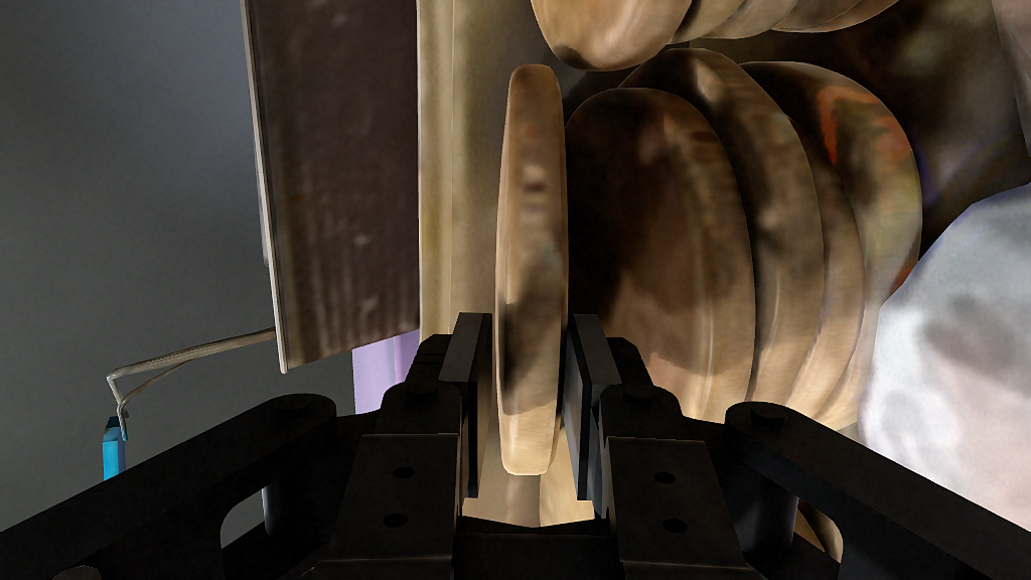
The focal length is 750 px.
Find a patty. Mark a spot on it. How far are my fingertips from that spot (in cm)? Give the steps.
Where the fingertips would meet: pixel (527, 369), depth ≈ 15.4 cm
Patty: pixel (534, 306), depth ≈ 14.2 cm
Ahead = object depth - fingertip depth = 14.2 - 15.4 = -1.2 cm
Right of the fingertips ≈ 0.1 cm
Down from the fingertips ≈ -1.3 cm
Straight-line distance = √(ahead² + right² + down²) = √((-1.2)² + 0.1² + (-1.3)²) = 1.8 cm
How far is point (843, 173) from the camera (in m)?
0.161
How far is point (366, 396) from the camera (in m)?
1.453
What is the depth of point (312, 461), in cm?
10.6
